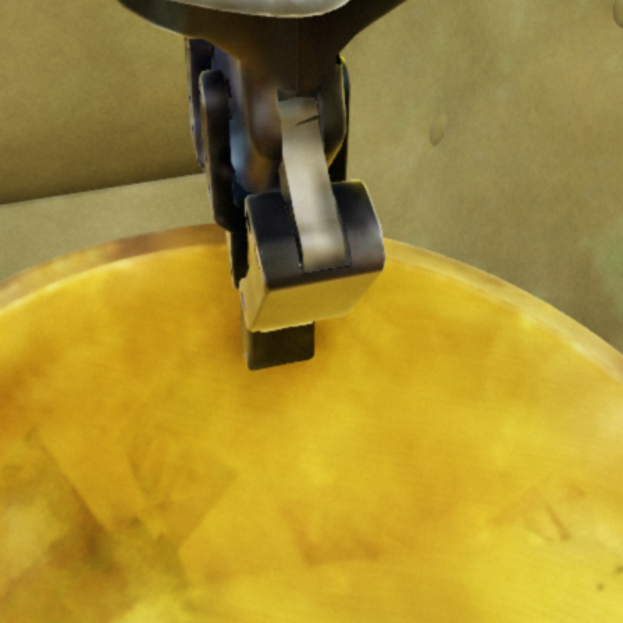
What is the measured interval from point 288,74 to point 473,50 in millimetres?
337

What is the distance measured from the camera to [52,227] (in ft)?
2.174

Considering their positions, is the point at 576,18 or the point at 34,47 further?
the point at 34,47

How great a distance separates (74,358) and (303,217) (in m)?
0.107

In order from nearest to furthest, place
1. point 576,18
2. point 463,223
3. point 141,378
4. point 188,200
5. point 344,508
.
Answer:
point 141,378, point 344,508, point 576,18, point 463,223, point 188,200

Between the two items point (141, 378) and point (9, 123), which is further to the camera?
point (9, 123)

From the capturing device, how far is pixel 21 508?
32.9 cm

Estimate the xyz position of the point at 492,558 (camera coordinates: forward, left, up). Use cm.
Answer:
(36.6, -6.1, -8.3)

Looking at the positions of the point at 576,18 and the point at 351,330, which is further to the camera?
the point at 576,18

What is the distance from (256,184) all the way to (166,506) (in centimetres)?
14.1

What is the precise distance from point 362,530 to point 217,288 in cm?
10.9

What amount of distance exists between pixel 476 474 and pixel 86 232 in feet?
1.204

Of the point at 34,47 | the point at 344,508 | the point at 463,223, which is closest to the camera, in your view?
the point at 344,508

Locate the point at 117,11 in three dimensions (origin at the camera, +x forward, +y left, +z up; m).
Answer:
(0.608, 0.107, 0.165)

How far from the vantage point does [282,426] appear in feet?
1.188

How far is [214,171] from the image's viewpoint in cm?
26.7

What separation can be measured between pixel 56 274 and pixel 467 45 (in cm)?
32.9

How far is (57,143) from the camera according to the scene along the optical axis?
0.658 m

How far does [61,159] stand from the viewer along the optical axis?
0.672 meters

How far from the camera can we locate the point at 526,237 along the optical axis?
0.503 meters

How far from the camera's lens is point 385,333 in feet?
1.119

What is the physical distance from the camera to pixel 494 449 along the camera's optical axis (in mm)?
356

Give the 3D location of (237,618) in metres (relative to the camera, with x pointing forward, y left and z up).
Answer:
(0.372, 0.025, -0.104)
